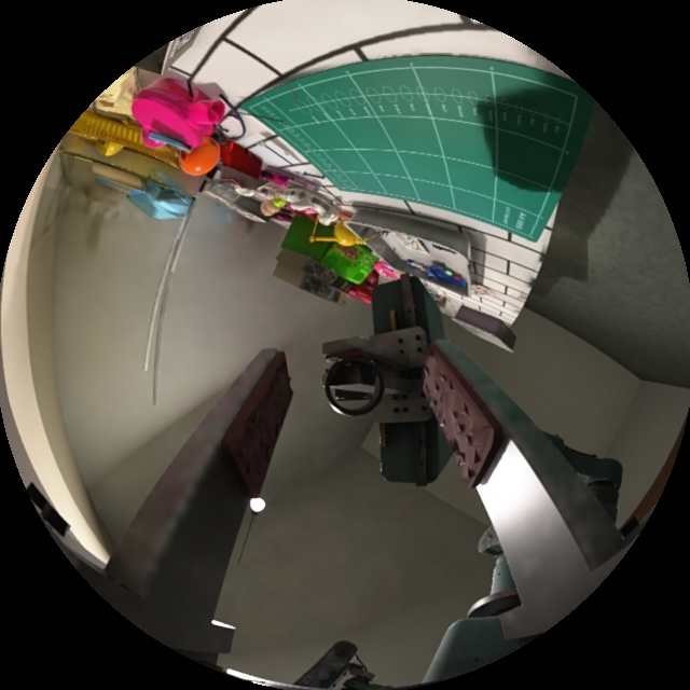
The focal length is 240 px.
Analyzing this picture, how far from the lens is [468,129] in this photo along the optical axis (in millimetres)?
112

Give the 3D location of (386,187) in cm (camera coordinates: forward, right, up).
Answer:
(27.3, 5.6, 21.2)

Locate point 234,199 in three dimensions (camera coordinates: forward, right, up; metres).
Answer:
(0.519, -0.296, 0.388)

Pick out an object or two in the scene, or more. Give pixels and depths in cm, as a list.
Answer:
- pink rounded container (196, 120): 13.7 cm
- black ring (374, 402): 8.7 cm
- metal tray (447, 260): 47.0 cm
- green cutting mat (459, 163): 15.9 cm

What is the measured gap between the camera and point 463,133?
11.9 cm

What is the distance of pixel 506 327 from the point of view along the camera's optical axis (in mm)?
807

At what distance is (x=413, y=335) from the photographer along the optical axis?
15.1cm

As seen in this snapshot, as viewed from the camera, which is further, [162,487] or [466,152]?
[466,152]

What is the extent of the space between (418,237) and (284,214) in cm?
47.4

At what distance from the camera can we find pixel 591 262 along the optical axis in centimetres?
77.3

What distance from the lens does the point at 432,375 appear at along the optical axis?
0.064 metres

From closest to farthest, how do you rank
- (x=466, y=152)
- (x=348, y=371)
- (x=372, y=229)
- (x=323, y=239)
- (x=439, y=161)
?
(x=348, y=371) < (x=466, y=152) < (x=439, y=161) < (x=372, y=229) < (x=323, y=239)

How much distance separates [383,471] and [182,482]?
0.158 metres

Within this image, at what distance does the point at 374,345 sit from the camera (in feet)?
0.343

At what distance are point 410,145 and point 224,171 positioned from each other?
0.361 metres

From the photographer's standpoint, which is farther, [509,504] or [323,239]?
[323,239]

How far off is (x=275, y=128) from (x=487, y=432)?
33.0 centimetres

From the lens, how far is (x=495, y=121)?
0.089 m
